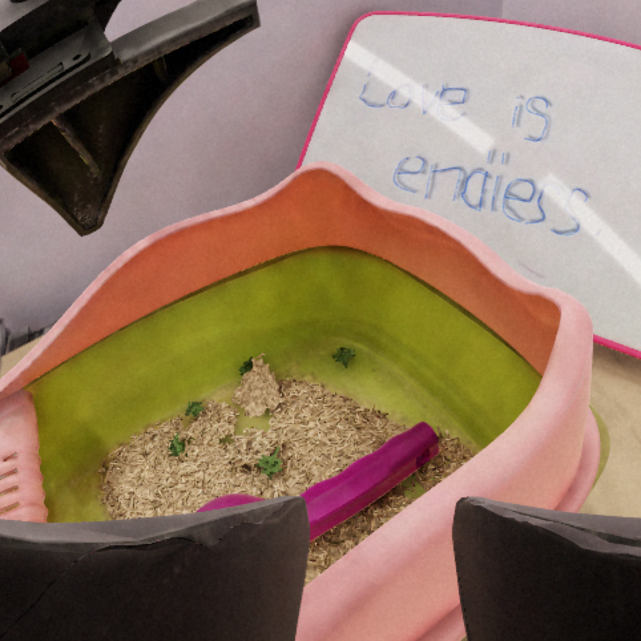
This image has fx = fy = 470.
[INFO] straight-line distance the purple scoop at (322, 502) to the point at (194, 254): 7.1in
[INFO] distance the point at (535, 188) to the point at (358, 427): 10.1in
[INFO] camera depth of the purple scoop at (322, 502): 9.6in
[INFO] the point at (294, 101) depth (from camera): 20.4in
[INFO] distance camera to the point at (275, 216): 12.7in
[INFO] deeper of the point at (194, 254) and the point at (456, 41): the point at (456, 41)
[INFO] greater camera distance (the point at (113, 4), the point at (535, 188)): the point at (535, 188)
